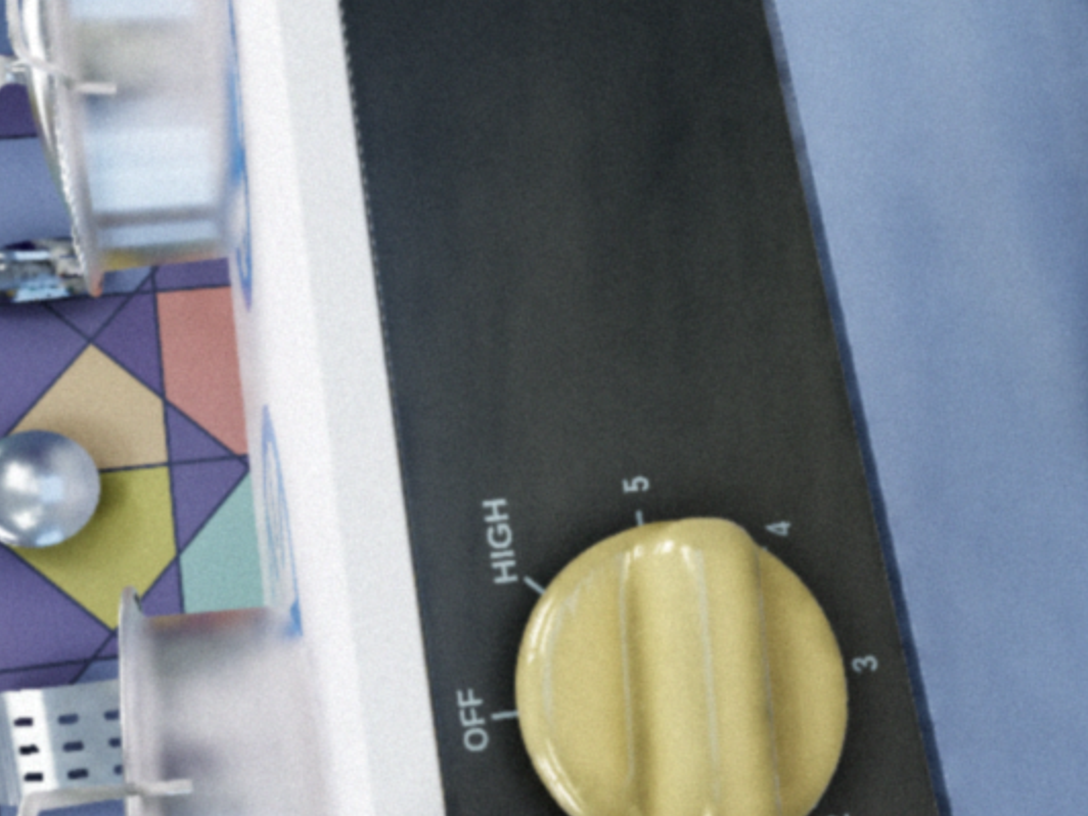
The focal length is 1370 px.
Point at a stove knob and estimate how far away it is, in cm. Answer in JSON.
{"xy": [720, 759], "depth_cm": 14.1}
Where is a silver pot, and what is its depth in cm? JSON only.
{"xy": [174, 187], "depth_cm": 26.9}
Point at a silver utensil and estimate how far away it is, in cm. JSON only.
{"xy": [23, 270], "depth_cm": 38.1}
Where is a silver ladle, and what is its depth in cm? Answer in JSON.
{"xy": [39, 465], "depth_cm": 36.3}
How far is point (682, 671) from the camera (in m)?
0.144
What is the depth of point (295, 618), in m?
0.247
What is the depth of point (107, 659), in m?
0.371
